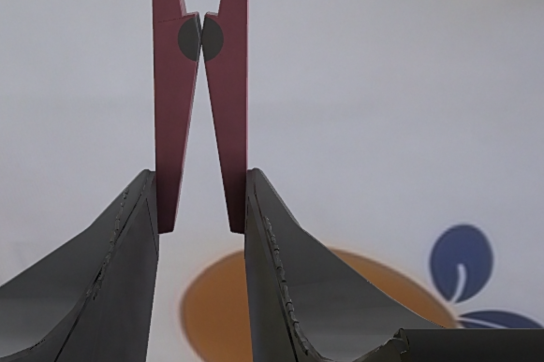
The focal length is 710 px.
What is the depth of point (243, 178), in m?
0.142
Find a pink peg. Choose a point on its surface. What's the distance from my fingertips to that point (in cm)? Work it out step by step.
Where the fingertips would meet: pixel (199, 163), depth ≈ 14.3 cm
Pink peg: pixel (175, 34), depth ≈ 13.7 cm
Forward = object depth - fingertip depth = 13.7 - 14.3 = -0.6 cm
Right of the fingertips ≈ -0.4 cm
Down from the fingertips ≈ -2.6 cm
Distance = √(forward² + right² + down²) = √((-0.6)² + (-0.4)² + (-2.6)²) = 2.7 cm
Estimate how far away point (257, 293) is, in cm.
11.4
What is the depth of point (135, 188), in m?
0.130
